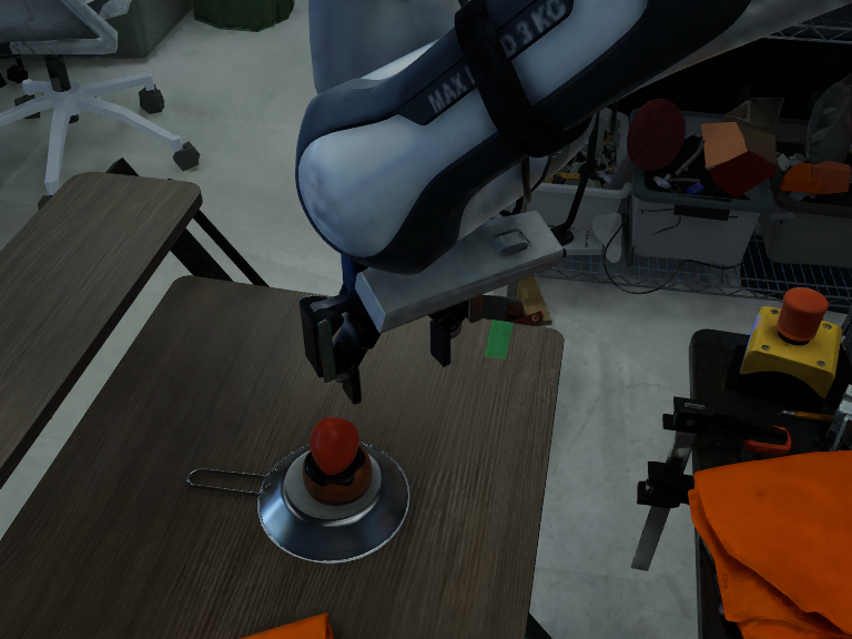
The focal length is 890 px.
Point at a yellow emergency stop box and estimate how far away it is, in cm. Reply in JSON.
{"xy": [798, 375], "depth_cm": 80.4}
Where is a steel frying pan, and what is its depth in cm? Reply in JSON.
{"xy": [292, 519], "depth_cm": 75.6}
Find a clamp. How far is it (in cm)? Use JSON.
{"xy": [672, 489], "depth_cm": 83.1}
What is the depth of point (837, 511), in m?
0.693
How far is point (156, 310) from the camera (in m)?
0.985
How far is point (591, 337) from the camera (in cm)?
201.2
